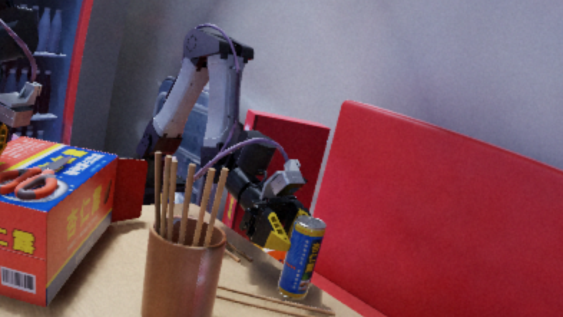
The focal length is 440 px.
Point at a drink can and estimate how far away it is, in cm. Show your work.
Location: (304, 234)
Endpoints: (289, 298), (312, 216)
Apparent size = sqrt((312 - 289)^2 + (298 - 216)^2) = 85 px
Real size: about 13.9 cm
Depth = focal length * real size / apparent size = 440 * 13.9 / 85 = 72.0 cm
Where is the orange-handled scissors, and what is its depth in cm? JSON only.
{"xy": [22, 185], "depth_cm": 49.4}
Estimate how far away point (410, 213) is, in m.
1.272
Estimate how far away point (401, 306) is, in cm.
130.5
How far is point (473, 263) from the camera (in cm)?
113.6
